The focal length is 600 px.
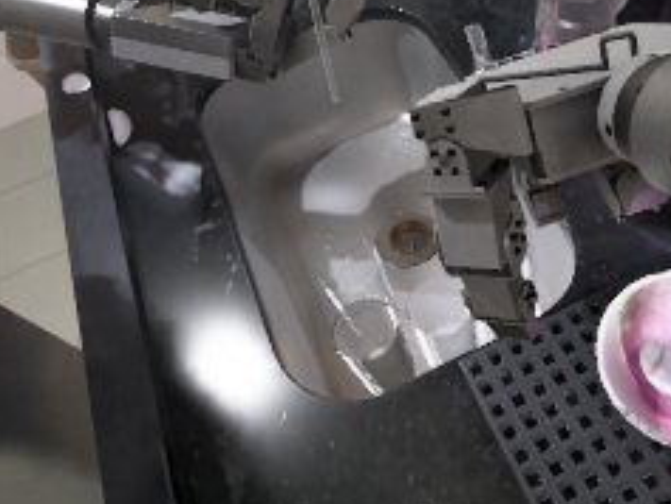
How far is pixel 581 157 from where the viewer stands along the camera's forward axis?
0.726 ft

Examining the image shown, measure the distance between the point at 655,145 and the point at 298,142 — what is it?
27.59 inches

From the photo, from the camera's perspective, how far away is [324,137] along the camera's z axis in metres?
0.844

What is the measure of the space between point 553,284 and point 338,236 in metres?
0.279

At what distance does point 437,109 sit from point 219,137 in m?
0.556

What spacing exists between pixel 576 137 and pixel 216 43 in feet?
1.133

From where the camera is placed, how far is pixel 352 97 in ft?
2.691

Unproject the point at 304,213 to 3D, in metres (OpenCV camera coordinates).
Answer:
(-0.034, -0.051, 0.798)

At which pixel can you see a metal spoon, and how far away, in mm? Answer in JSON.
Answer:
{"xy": [658, 366], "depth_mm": 409}

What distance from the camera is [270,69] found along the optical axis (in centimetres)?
50.5

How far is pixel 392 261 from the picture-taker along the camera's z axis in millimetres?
728

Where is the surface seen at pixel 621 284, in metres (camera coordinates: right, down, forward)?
(0.233, 0.026, 0.456)

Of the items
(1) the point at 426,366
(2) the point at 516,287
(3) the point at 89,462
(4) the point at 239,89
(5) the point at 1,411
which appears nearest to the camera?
(2) the point at 516,287

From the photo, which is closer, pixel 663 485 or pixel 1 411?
pixel 663 485

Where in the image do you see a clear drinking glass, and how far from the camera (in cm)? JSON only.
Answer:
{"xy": [349, 270], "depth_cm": 65.2}

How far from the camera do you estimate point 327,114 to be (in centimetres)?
83.0

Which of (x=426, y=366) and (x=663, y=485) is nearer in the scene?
(x=663, y=485)

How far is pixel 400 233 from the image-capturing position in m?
0.765

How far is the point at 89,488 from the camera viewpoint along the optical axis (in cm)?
57.0
